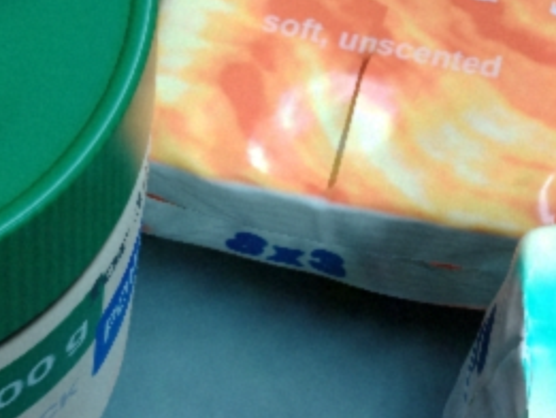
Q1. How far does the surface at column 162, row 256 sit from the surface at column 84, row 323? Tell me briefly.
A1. It comes to 56 mm.

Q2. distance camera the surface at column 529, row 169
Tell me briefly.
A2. It's 385 mm away.

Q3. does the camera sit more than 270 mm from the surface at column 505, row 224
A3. yes

